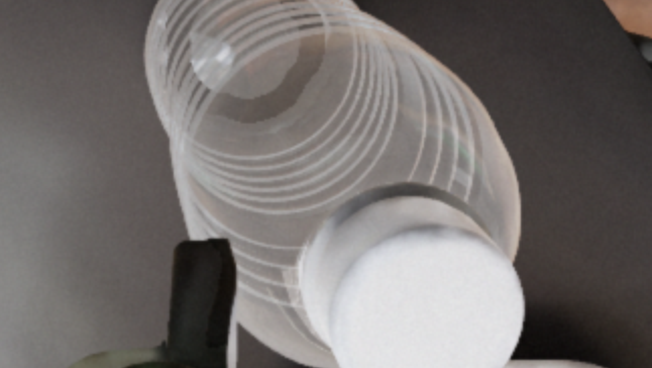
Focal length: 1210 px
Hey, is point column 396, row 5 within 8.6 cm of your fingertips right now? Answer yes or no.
no
